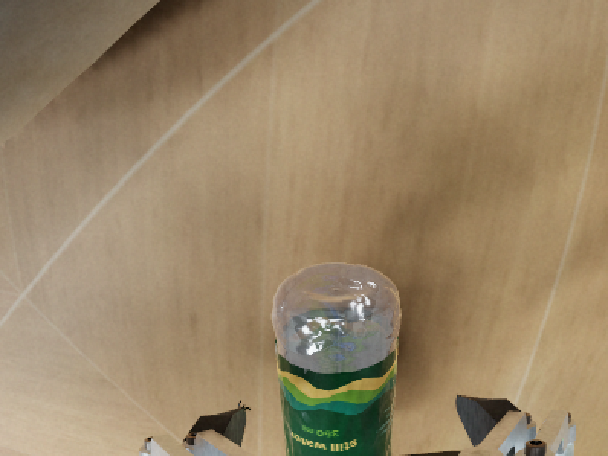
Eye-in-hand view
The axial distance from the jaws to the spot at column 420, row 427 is 5 centimeters.
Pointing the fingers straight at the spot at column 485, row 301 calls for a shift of 7 centimeters to the right and 4 centimeters up.
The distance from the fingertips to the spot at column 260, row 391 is 7 centimeters.
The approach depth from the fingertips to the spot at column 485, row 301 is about 2 centimeters.
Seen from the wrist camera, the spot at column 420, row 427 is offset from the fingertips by 4 centimeters to the right.
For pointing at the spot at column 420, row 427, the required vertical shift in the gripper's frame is down.
